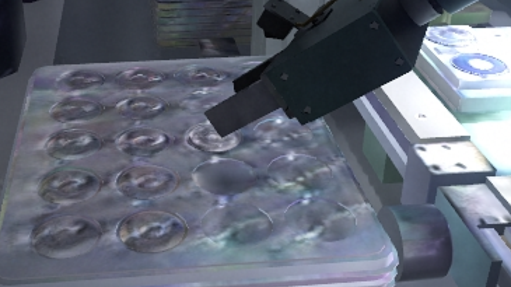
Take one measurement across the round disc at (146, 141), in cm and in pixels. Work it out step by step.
True size ≈ 4.5 cm
Edge pixels: (117, 141), (170, 141)
Size in the image = 170 - 117 = 53 px
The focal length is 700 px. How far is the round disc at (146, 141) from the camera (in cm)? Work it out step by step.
Depth = focal length * true size / size in the image = 700 * 4.5 / 53 = 59.4 cm
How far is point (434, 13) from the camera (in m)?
0.459
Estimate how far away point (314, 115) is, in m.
0.453
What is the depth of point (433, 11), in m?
0.458
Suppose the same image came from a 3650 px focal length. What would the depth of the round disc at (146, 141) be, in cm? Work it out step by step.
Depth = focal length * true size / size in the image = 3650 * 4.5 / 53 = 309.9 cm
